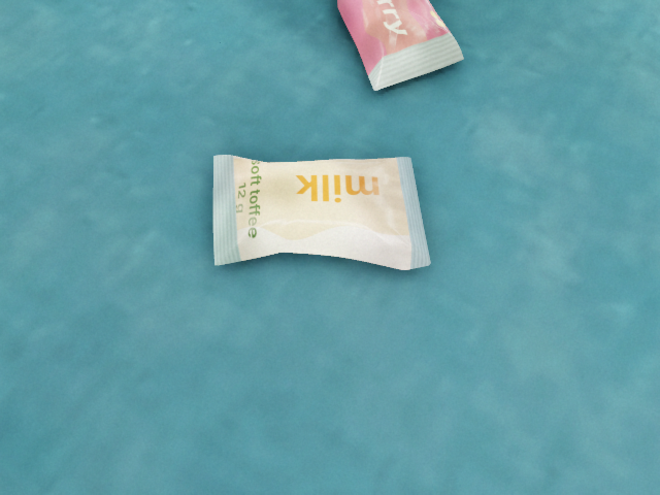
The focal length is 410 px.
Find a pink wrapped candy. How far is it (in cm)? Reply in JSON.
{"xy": [383, 44], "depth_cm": 16.2}
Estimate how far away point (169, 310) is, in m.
0.131
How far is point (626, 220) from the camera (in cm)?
15.4
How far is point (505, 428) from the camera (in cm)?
12.4
